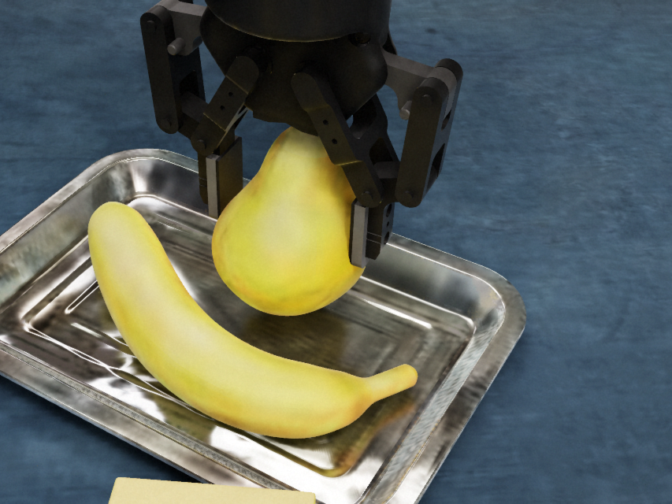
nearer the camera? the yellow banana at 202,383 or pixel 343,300 Between the yellow banana at 202,383 and pixel 343,300, the one that comes first in depth is the yellow banana at 202,383.
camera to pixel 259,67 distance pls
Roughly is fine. Pixel 259,67 has a depth from the camera of 41cm.
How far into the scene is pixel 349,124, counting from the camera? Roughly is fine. From the lens, pixel 349,124 is about 64cm away.
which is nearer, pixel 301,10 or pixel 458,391 In the depth comparison of pixel 301,10 and pixel 458,391, the closer one is pixel 301,10.
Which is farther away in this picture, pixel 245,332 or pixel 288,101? Comparing pixel 288,101 and pixel 245,332, the more distant object is pixel 245,332.
